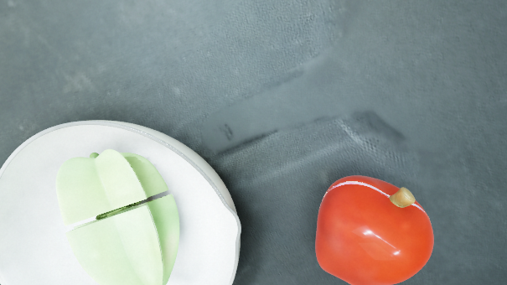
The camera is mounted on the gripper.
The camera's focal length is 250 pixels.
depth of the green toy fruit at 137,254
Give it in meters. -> Somewhere near 0.118 m.
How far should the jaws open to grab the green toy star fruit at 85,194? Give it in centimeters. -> It's about 3.0 cm across.
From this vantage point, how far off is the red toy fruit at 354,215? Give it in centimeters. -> Approximately 10.8 cm.
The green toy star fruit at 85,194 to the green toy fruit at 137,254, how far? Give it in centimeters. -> Around 3.6 cm.
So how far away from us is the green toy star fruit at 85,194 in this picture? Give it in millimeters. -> Depth: 111 mm.
